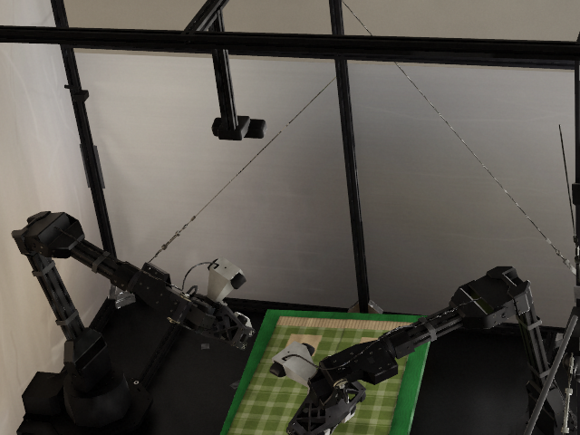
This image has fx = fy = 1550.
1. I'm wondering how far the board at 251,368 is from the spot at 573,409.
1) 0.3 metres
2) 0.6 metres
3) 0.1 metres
2
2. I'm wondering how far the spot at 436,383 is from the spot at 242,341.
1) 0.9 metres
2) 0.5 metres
2
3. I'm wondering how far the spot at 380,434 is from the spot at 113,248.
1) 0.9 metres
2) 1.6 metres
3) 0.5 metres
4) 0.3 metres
1
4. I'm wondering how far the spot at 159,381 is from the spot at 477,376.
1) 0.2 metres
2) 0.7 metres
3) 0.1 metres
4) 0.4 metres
2
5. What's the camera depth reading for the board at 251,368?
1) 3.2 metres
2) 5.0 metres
1
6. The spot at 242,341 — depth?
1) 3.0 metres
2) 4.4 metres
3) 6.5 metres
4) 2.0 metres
1
